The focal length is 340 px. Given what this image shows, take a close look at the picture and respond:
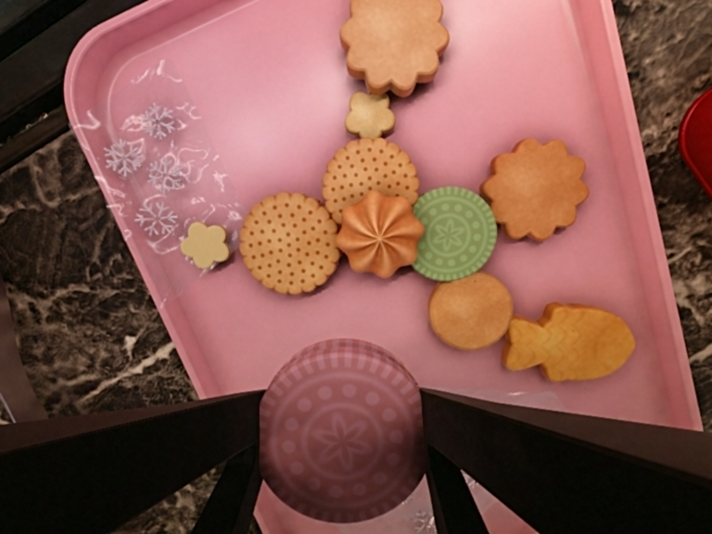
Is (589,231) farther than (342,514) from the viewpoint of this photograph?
Yes

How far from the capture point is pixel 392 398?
0.244 ft

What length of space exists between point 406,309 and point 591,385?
9.7cm

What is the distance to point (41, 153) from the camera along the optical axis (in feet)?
0.543

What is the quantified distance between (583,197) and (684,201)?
0.050 m

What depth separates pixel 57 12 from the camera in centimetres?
16.1

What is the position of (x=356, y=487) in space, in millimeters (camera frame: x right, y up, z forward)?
(0, -49, 77)

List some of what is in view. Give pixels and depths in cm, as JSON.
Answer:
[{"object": "green round cookie", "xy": [447, 242], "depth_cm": 14.5}, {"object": "pink round cookie", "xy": [371, 438], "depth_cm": 7.5}, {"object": "clear wrapper", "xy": [204, 204], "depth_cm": 15.6}, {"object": "swirl cookie", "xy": [386, 221], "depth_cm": 13.3}, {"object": "flower cookie", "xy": [393, 44], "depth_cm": 13.3}, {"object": "fish shaped cookie", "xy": [597, 333], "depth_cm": 15.0}]

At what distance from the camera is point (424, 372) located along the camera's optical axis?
0.169 metres

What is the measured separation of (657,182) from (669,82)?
40 millimetres

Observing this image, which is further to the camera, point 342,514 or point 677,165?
point 677,165

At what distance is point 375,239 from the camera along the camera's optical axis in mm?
134

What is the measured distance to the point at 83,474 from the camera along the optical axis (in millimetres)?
30

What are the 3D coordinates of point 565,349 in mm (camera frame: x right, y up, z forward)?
(94, -37, 153)

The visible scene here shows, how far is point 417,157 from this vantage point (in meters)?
0.151

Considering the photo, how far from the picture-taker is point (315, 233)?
0.488ft

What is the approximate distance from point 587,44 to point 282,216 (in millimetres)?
141

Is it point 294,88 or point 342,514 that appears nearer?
point 342,514
